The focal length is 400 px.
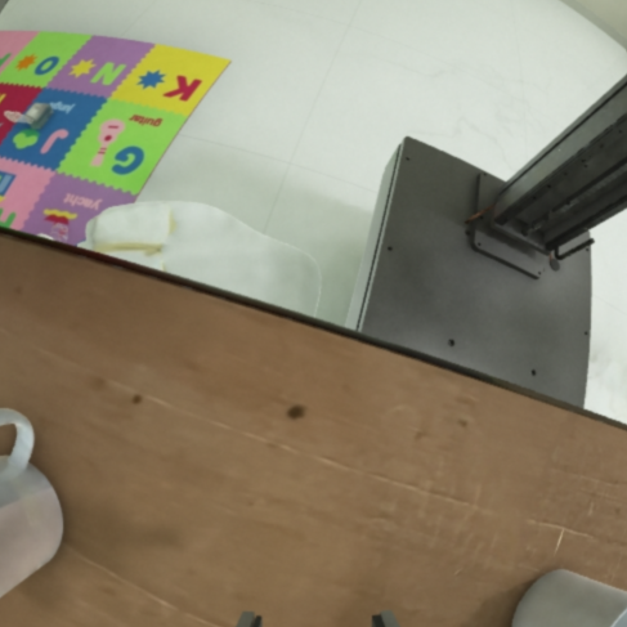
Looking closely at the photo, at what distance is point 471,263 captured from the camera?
2.257ft

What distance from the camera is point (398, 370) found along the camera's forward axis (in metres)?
0.269

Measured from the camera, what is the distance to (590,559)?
10.20 inches

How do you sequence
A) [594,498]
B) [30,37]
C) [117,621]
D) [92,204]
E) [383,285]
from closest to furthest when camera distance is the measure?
[117,621] < [594,498] < [383,285] < [92,204] < [30,37]

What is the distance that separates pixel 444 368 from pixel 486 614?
0.680 ft

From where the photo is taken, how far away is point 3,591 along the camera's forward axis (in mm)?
123

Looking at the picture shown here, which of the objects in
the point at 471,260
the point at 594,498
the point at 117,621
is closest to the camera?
the point at 117,621

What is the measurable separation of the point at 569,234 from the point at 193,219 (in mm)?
726

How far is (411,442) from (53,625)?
0.296m

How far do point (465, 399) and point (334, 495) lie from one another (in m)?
0.117

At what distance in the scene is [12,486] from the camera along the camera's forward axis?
0.163 meters

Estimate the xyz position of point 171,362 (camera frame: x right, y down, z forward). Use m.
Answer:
(-0.091, 0.030, 0.243)

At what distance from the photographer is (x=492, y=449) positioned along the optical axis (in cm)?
26.7

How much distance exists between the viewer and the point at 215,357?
249 millimetres

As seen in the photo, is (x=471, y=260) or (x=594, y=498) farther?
(x=471, y=260)

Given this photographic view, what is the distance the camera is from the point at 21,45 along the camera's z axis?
3.486 ft

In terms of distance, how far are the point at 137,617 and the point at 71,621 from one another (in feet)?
0.175

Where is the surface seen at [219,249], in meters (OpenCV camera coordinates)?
(-0.188, -0.131, 0.782)

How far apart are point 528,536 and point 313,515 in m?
0.183

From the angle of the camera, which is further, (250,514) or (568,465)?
(568,465)

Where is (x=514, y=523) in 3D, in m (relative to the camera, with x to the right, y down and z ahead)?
(0.160, 0.162, 0.256)

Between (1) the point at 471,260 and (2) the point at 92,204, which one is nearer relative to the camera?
(1) the point at 471,260

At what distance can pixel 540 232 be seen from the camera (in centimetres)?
67.5
